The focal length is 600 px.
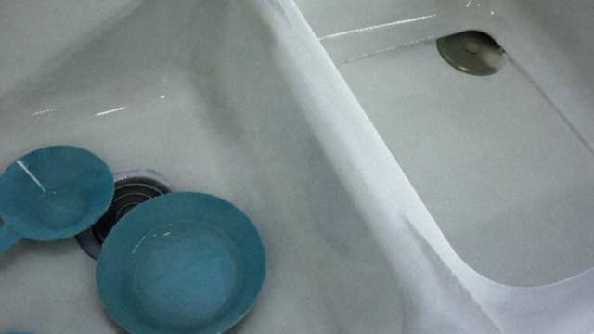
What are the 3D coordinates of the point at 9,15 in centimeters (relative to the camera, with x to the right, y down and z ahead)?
(-25.3, -13.4, 53.1)

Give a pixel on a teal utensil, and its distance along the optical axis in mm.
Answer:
(46, 189), 578 mm

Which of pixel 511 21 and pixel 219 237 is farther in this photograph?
pixel 511 21

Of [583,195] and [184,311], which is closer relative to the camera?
[184,311]

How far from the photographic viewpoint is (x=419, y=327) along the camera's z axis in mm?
379

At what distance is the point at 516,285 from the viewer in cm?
57.6

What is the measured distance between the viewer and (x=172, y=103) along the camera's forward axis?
0.654 metres

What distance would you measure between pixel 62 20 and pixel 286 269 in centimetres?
30.9

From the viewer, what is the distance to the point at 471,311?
0.374m

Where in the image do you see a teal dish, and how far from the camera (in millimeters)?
(192, 250), 563 millimeters

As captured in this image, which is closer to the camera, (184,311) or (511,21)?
(184,311)

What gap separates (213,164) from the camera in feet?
2.026

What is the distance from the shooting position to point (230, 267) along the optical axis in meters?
0.556

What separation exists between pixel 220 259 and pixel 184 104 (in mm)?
188

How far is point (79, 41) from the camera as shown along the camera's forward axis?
0.581m

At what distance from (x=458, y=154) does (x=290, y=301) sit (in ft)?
0.846

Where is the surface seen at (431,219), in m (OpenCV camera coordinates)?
(0.095, 0.037, 0.427)

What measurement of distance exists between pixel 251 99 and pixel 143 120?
0.142m

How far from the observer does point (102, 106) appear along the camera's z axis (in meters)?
0.635
